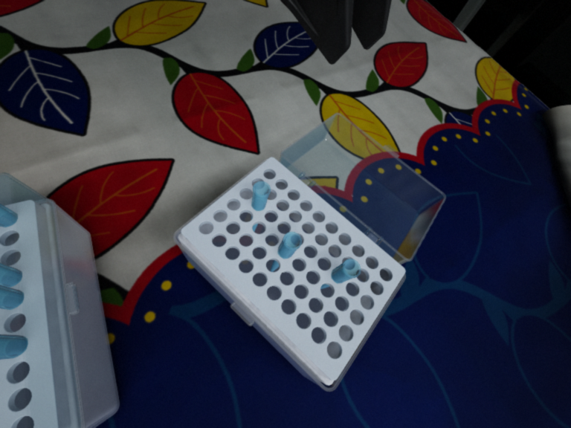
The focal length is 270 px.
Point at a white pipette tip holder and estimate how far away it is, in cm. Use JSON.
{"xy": [370, 197], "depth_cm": 24.5}
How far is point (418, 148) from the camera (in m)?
0.293
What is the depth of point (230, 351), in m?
0.183
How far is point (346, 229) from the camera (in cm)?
16.9
